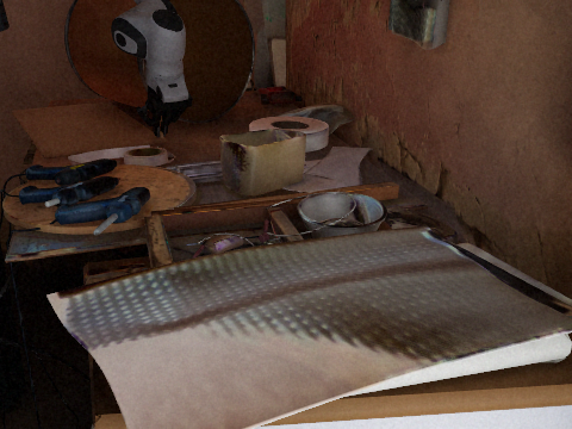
Operator: Which is nearer to us in this shot, the blue glue gun @ x=80, y=213 or the silver textured sheet @ x=303, y=328?
Robot: the silver textured sheet
Operator: What's the camera depth reading for the stained beige tub @ x=284, y=159?
Robot: 1.302 meters
Operator: Range to pixel x=125, y=196?
Robot: 1.148 meters
Operator: distance camera pixel x=449, y=263
Robot: 0.824 meters
Operator: Find the real distance, not the image one, between pixel x=125, y=196 and the silver textured sheet @ x=303, y=328.
Robot: 0.598 meters
Operator: Give me the range from the camera to pixel x=140, y=32.
Robot: 1.441 meters
Operator: I'd like the distance from the camera to pixel x=322, y=395.
Robot: 0.568 meters
Operator: I want the one farther from the camera, pixel x=178, y=92 or pixel x=22, y=372.
Robot: pixel x=22, y=372
